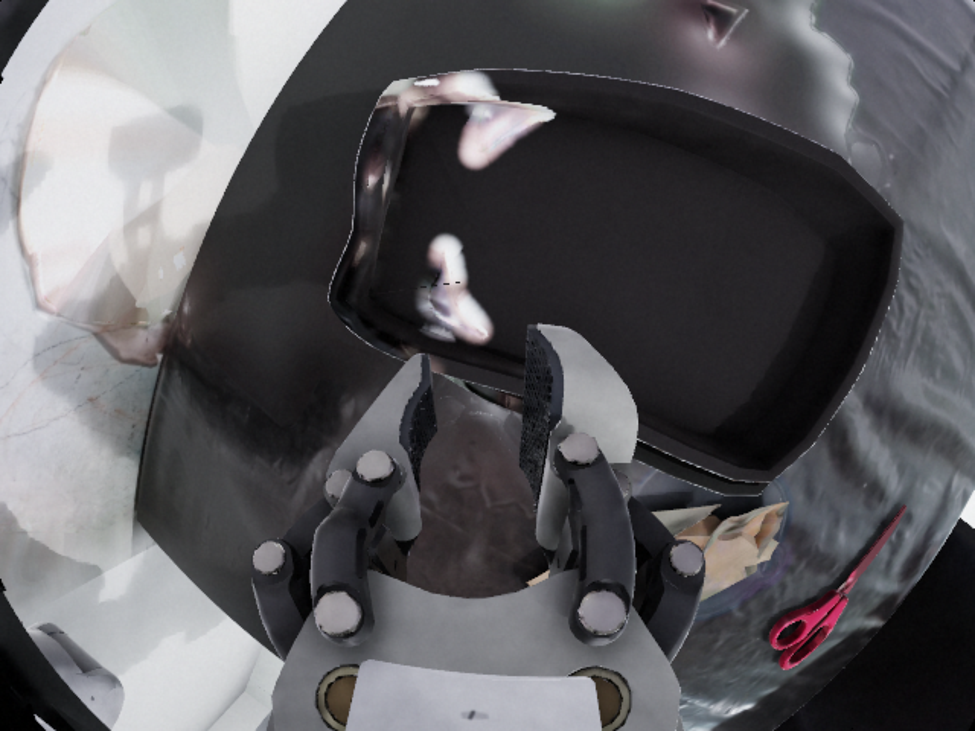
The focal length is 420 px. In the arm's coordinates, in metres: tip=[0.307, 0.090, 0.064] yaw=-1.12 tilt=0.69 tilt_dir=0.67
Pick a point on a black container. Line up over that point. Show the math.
Black container: pixel (549, 217)
Spot straight below the gripper: (512, 344)
Gap right in the picture ≈ 0.022 m
Gap up in the picture ≈ 0.062 m
Picture right, in the arm's axes = (cos(yaw), sin(yaw)) = (cos(-1.12), sin(-1.12)) = (0.436, -0.900)
Picture up, in the arm's axes = (-sin(yaw), cos(yaw)) = (0.900, 0.436)
Move = gap right × picture right + gap up × picture up = 0.022 × (0.436, -0.900) + 0.062 × (0.900, 0.436) = (0.065, 0.007) m
Goal = tip + move = (0.307, 0.090) + (0.065, 0.007) = (0.372, 0.097) m
Length of the move = √(0.065² + 0.007²) = 0.065 m
Lined up before the move (within 0.02 m)? 0.065 ≥ 0.02, so no
